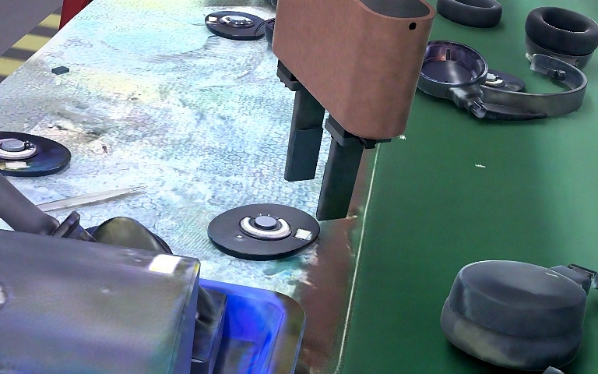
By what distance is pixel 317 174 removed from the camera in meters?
1.031

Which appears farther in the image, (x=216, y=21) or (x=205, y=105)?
(x=216, y=21)

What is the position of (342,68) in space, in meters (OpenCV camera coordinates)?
(0.027, -0.074, 0.722)

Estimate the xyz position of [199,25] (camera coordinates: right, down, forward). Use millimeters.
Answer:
(-119, -194, 1387)

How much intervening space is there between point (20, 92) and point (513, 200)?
482mm

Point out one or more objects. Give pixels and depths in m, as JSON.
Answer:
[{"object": "black headphones", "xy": [543, 314], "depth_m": 0.743}, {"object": "black speaker plate", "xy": [267, 238], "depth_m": 0.891}]

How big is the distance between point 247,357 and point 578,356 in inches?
9.29

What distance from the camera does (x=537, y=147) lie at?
3.808ft

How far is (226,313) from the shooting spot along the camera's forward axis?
2.495 feet

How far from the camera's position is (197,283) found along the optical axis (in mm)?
641

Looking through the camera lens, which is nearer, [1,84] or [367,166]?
[367,166]

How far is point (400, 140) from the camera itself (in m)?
1.133

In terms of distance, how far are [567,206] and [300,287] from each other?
0.313 meters

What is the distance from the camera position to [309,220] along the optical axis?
93.1 centimetres

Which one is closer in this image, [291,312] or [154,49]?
[291,312]

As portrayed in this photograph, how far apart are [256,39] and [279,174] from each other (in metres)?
0.374

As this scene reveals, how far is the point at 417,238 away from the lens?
3.097ft

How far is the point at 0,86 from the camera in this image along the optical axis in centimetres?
113.0
